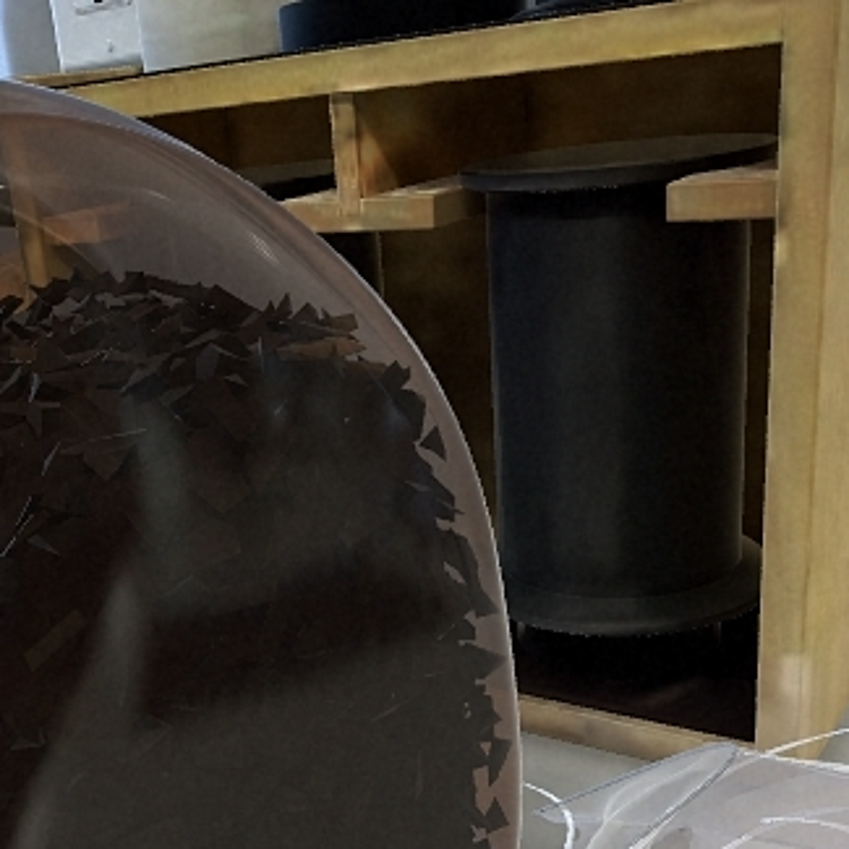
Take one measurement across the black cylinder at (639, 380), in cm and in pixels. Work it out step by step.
Real size ≈ 15.2 cm
Endpoints: (615, 141), (669, 673)
Apparent size = √((669 - 615)² + (673 - 141)²) = 535 px
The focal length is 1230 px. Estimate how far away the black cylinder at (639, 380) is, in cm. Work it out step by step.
Distance = focal length × real size / apparent size = 1230 × 15.2 / 535 = 34.9 cm
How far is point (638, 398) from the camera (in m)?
0.33
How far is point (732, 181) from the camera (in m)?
0.28
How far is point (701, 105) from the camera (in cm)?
38.0
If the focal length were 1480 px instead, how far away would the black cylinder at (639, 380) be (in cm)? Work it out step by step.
Distance = focal length × real size / apparent size = 1480 × 15.2 / 535 = 42.0 cm
